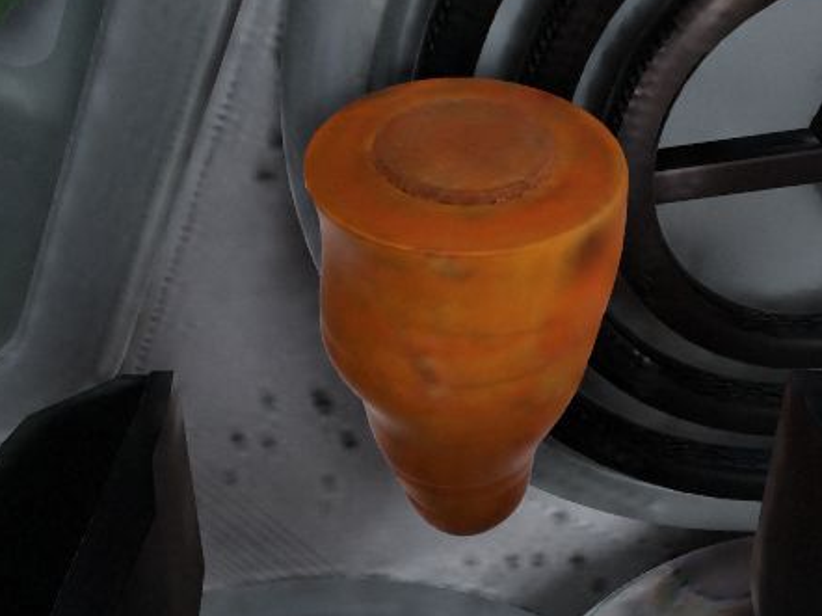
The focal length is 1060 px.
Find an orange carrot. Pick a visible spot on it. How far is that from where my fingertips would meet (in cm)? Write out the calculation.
Where the fingertips would meet: pixel (480, 478), depth ≈ 9.5 cm
Orange carrot: pixel (516, 227), depth ≈ 9.5 cm
Ahead = object depth - fingertip depth = 9.5 - 9.5 = 0.0 cm
Right of the fingertips ≈ 0.3 cm
Down from the fingertips ≈ -2.2 cm
Distance = √(ahead² + right² + down²) = √(0.0² + 0.3² + (-2.2)²) = 2.2 cm
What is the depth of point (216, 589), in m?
0.19
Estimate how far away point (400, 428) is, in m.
0.11
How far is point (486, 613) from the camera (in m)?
0.19
